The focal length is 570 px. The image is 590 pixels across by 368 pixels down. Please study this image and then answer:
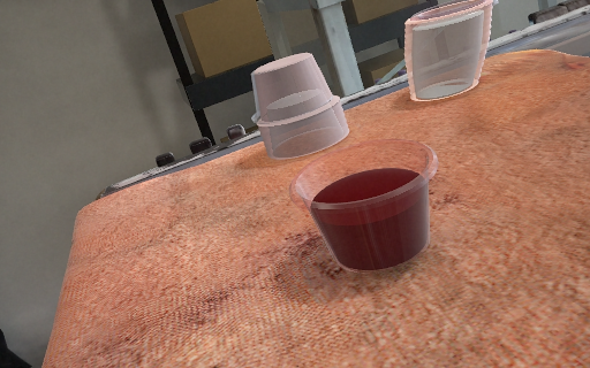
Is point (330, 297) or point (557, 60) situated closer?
point (330, 297)

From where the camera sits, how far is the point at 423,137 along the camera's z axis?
0.867 ft

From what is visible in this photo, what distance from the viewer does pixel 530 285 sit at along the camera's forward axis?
0.458 feet

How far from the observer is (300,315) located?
15.8cm

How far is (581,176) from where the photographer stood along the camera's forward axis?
0.18 meters

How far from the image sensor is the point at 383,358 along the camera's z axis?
0.431 feet

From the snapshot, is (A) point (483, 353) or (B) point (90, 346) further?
(B) point (90, 346)

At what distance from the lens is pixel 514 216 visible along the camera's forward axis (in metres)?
0.17

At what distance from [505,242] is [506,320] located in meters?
0.04

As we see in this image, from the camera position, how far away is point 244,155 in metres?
0.32

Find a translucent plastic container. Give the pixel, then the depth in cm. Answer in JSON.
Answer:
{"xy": [435, 12], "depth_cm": 32.9}

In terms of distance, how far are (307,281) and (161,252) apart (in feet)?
0.25

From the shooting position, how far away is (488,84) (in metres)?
0.31

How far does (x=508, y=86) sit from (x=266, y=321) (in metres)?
0.20

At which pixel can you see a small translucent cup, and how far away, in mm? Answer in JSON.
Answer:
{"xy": [271, 92], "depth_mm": 285}

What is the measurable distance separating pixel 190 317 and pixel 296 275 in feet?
0.12

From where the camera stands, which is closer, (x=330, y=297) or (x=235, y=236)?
(x=330, y=297)

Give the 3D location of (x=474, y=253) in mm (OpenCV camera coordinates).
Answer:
(50, 20, 161)

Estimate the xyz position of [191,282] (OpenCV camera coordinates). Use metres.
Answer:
(-0.035, 0.033, 0.194)
